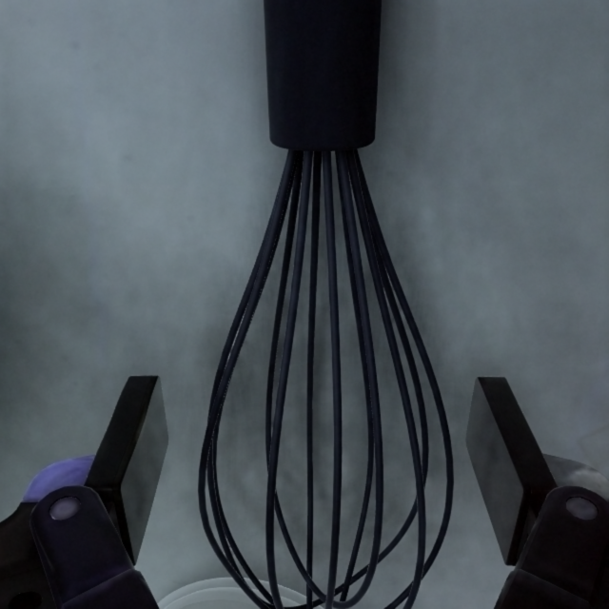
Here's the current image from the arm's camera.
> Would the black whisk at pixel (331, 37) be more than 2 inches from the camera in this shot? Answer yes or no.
Yes.
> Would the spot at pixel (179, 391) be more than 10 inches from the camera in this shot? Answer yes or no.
No.
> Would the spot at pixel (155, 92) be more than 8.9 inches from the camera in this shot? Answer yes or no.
No.
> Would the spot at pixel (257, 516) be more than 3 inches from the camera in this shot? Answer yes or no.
Yes.
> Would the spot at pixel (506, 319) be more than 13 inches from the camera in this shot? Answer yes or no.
No.
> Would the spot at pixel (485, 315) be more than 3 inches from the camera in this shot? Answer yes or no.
Yes.
